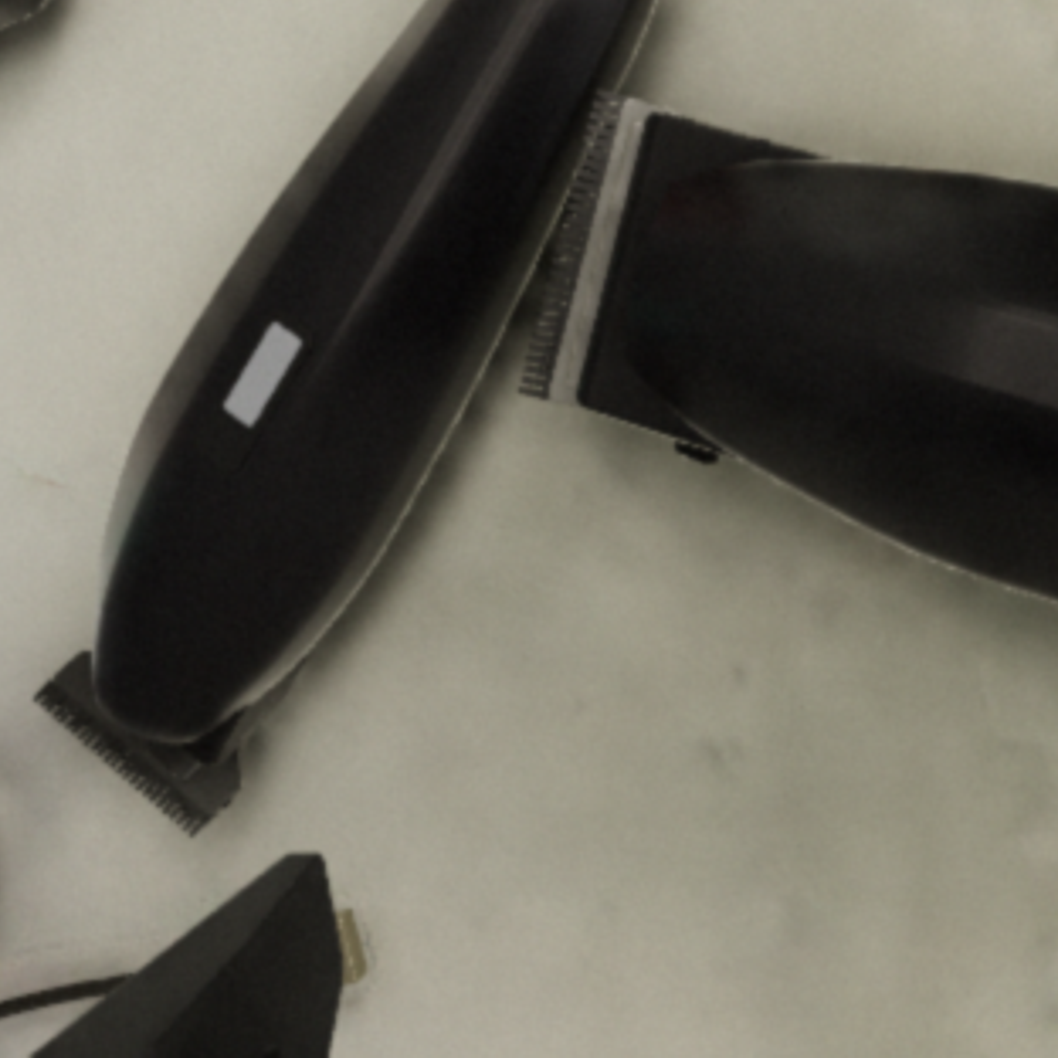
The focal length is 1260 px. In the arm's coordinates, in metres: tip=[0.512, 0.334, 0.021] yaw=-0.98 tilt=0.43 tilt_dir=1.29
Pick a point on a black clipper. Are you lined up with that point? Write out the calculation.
Black clipper: pixel (900, 313)
Spot straight below the gripper: (880, 620)
Error right in the picture ~ 0.010 m
Error up in the picture ~ 0.047 m
Picture right, in the arm's axes = (cos(yaw), sin(yaw)) = (cos(-0.98), sin(-0.98)) = (0.557, -0.830)
Picture up, in the arm's axes = (-sin(yaw), cos(yaw)) = (0.830, 0.557)
Move = error right * picture right + error up * picture up = 0.010 * (0.557, -0.830) + 0.047 * (0.830, 0.557) = (0.045, 0.018) m
Target = tip + move = (0.512, 0.334) + (0.045, 0.018) = (0.557, 0.352) m
Distance to move = sqrt(0.045**2 + 0.018**2) = 0.048 m
Lined up (within 0.02 m)? 0.048 >= 0.02, so no
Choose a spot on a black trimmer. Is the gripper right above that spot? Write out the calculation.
Black trimmer: pixel (262, 469)
Spot straight below the gripper: (880, 620)
Error right in the picture ~ -0.085 m
Error up in the picture ~ 0.026 m
Picture right, in the arm's axes = (cos(yaw), sin(yaw)) = (cos(-0.98), sin(-0.98)) = (0.557, -0.830)
Picture up, in the arm's axes = (-sin(yaw), cos(yaw)) = (0.830, 0.557)
Move = error right * picture right + error up * picture up = -0.085 * (0.557, -0.830) + 0.026 * (0.830, 0.557) = (-0.026, 0.085) m
Target = tip + move = (0.512, 0.334) + (-0.026, 0.085) = (0.486, 0.419) m
Distance to move = sqrt((-0.026)**2 + 0.085**2) = 0.089 m
Lined up (within 0.02 m)? 0.089 >= 0.02, so no
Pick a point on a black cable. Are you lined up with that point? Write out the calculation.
Black cable: pixel (1, 1012)
Spot straight below the gripper: (880, 620)
Error right in the picture ~ -0.166 m
Error up in the picture ~ -0.082 m
Picture right, in the arm's axes = (cos(yaw), sin(yaw)) = (cos(-0.98), sin(-0.98)) = (0.557, -0.830)
Picture up, in the arm's axes = (-sin(yaw), cos(yaw)) = (0.830, 0.557)
Move = error right * picture right + error up * picture up = -0.166 * (0.557, -0.830) + (-0.082) * (0.830, 0.557) = (-0.161, 0.092) m
Target = tip + move = (0.512, 0.334) + (-0.161, 0.092) = (0.351, 0.426) m
Distance to move = sqrt((-0.161)**2 + 0.092**2) = 0.185 m
Lined up (within 0.02 m)? 0.185 >= 0.02, so no
